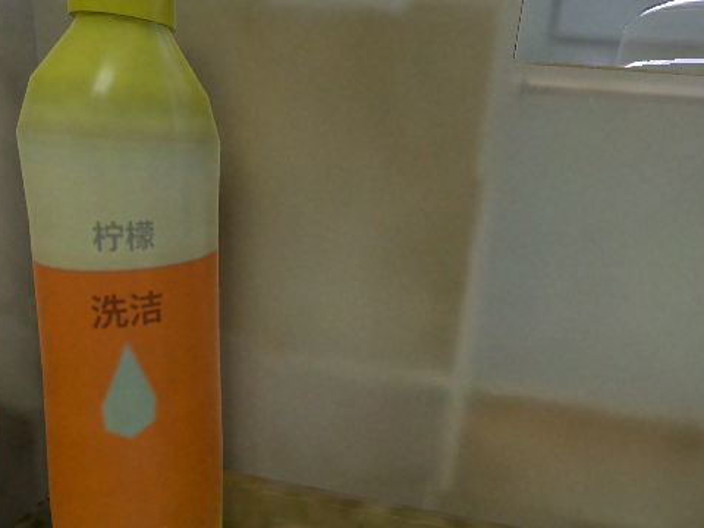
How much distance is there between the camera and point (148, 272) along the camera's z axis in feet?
0.478

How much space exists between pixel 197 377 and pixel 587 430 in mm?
165

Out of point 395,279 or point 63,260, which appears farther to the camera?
point 395,279

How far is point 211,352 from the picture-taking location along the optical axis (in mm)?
176

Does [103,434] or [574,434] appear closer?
[103,434]

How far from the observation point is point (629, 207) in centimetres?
17.9

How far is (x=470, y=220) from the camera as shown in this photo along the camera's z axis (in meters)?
0.191

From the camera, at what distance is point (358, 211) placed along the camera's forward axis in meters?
0.199

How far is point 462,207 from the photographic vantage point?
0.625 ft

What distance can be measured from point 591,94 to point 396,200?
82mm

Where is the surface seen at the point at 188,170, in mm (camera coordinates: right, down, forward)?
(-50, -29, 148)

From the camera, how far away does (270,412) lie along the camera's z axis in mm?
233

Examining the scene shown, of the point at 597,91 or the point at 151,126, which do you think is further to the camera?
the point at 597,91

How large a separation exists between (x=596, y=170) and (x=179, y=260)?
0.506ft

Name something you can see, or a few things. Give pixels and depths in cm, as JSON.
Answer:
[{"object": "dish soap bottle", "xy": [125, 368], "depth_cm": 14.9}]

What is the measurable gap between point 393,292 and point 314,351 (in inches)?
1.87

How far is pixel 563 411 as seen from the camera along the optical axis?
204mm

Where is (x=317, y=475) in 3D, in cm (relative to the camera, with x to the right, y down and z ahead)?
(-1.7, 10.6, 23.7)
